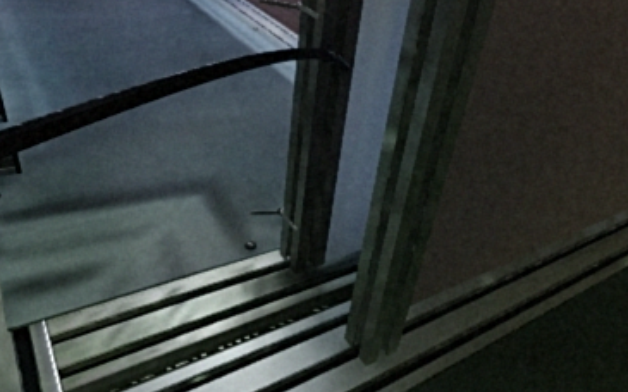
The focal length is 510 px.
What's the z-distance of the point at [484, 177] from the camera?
37.2 centimeters
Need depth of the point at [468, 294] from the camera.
44.4 centimeters
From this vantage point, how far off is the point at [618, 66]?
38.8 centimeters
